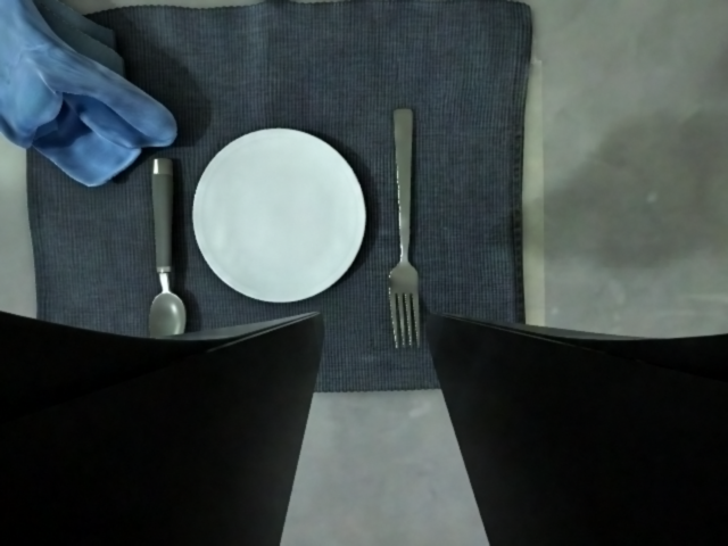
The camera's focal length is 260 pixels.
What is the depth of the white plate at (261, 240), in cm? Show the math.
True span ≈ 14.0 cm
Edge pixels: (279, 128), (279, 302)
Apparent span = 302 − 128 = 174 px
Distance from the camera = focal length × true span / apparent span = 260 × 14.0 / 174 = 20.9 cm
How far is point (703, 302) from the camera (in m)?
0.229
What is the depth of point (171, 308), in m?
0.225
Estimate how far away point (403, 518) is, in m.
0.235
